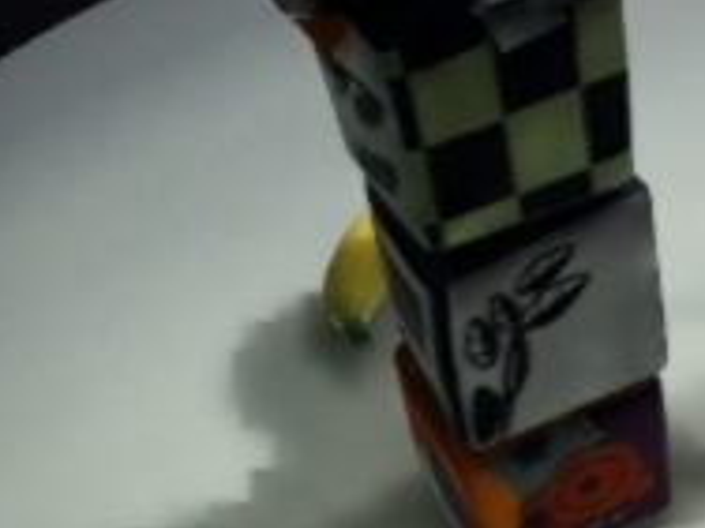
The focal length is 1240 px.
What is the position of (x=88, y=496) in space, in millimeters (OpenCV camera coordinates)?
(-124, 109, 573)

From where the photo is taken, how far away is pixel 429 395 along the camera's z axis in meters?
0.460

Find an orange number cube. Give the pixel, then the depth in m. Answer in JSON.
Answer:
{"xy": [579, 503], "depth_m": 0.458}

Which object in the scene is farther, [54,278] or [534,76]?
[54,278]

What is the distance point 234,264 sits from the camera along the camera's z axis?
0.698m

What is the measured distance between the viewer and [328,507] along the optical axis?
534 millimetres

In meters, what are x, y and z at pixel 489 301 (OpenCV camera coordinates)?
(0.043, 0.012, 0.391)

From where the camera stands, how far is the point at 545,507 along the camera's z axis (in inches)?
17.80

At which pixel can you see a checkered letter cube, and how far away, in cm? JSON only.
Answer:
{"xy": [526, 31], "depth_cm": 34.0}

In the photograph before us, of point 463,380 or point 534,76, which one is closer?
point 534,76

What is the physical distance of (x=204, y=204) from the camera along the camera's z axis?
757mm

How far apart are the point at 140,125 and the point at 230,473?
36.3 cm

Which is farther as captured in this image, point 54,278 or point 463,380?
point 54,278

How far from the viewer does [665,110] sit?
724mm

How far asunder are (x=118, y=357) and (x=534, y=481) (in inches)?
11.19

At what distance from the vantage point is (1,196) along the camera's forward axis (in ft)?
2.701

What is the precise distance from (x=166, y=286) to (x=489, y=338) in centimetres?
33.1

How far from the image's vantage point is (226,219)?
2.420ft

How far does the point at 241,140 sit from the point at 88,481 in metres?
0.297
